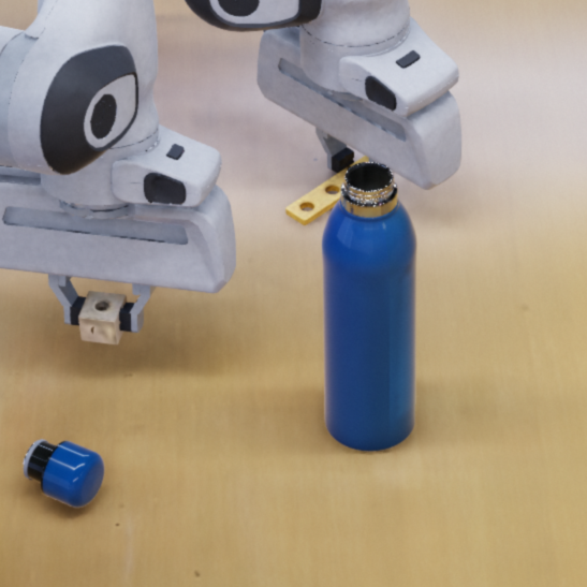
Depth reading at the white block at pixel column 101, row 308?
I'd estimate 205 centimetres.
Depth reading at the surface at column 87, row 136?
I'd estimate 185 centimetres.
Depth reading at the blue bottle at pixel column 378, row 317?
I'd estimate 191 centimetres.
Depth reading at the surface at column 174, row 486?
I'd estimate 198 centimetres.
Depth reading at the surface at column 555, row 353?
I'd estimate 208 centimetres.
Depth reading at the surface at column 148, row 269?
I'd estimate 200 centimetres.
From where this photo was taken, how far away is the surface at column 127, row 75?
The depth is 188 centimetres.
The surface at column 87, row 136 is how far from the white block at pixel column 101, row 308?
Close to 23 centimetres.
